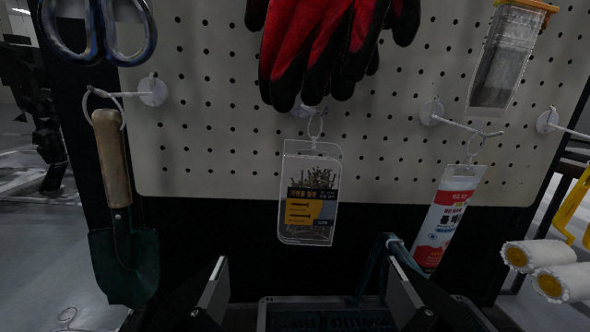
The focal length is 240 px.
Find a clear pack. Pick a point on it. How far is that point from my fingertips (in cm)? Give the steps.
Where the fingertips would meet: at (305, 256), depth ≈ 16.8 cm
Clear pack: at (302, 227), depth ≈ 25.9 cm
Ahead = object depth − fingertip depth = 25.9 − 16.8 = 9.1 cm
Right of the fingertips ≈ 0.1 cm
Down from the fingertips ≈ 0.3 cm
Straight-line distance = √(ahead² + right² + down²) = √(9.1² + 0.1² + 0.3²) = 9.1 cm
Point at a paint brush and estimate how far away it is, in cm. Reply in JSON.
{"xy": [528, 17], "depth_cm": 20.8}
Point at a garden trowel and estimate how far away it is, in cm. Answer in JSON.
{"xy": [121, 275], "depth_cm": 25.7}
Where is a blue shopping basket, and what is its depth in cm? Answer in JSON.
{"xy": [297, 311], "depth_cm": 32.5}
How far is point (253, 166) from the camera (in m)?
0.322
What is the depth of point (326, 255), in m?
0.458
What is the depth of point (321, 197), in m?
0.252
